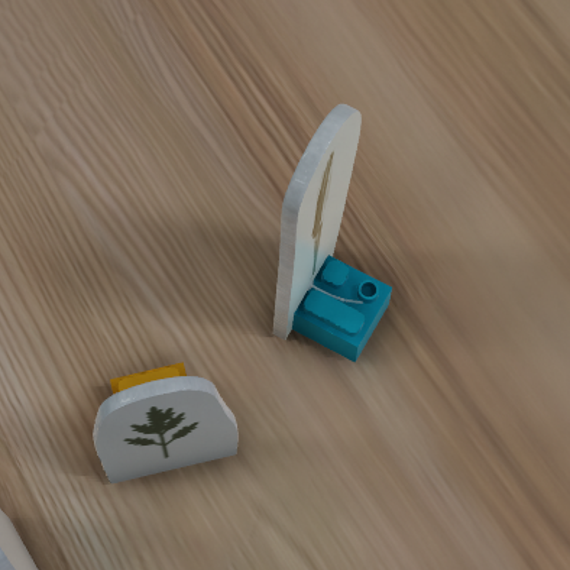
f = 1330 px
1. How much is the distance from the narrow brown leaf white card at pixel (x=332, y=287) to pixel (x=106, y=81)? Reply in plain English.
Somewhere around 159 mm.
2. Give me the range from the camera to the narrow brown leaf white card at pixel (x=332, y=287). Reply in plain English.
Its depth is about 576 mm.
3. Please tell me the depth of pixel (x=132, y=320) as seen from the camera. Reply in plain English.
590 mm or so.
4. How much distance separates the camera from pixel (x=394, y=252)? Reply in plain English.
It's about 605 mm away.
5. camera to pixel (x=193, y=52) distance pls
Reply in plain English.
Somewhere near 646 mm.
